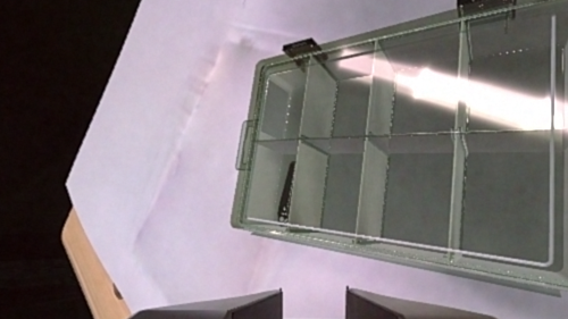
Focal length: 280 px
Looking at this photo, is the plastic organizer box at pixel 512,168 or the spot at 10,110 farther from where the picture was taken? Answer in a sentence.
=> Ranking the plastic organizer box at pixel 512,168 and the spot at 10,110 by depth, the farther comes out as the spot at 10,110.
From where this photo was taken, how far away is the spot at 91,72? Report lengths in inches. Answer in a sentence.
=> The depth of the spot at 91,72 is 44.5 inches.
distance from camera to the spot at 124,28? Report lengths in inches. Answer in a sentence.
=> Looking through the camera, the spot at 124,28 is about 46.4 inches away.
What's the range from the camera to the spot at 113,294? Report lengths in inches. Answer in a sentence.
=> In camera coordinates, the spot at 113,294 has a depth of 16.6 inches.
